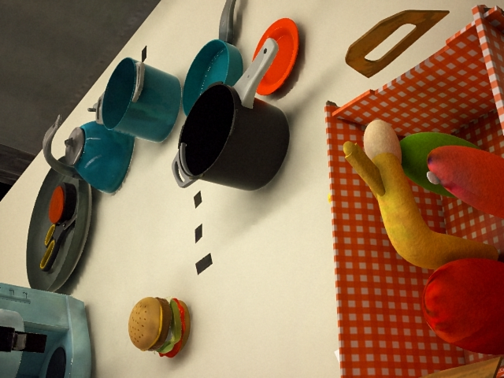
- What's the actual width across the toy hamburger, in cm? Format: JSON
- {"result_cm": 7.7}
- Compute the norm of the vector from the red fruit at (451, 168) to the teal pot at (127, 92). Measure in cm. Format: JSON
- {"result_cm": 78.0}
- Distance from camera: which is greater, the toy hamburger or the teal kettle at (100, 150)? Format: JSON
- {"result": "teal kettle"}
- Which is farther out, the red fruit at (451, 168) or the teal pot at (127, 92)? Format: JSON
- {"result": "teal pot"}
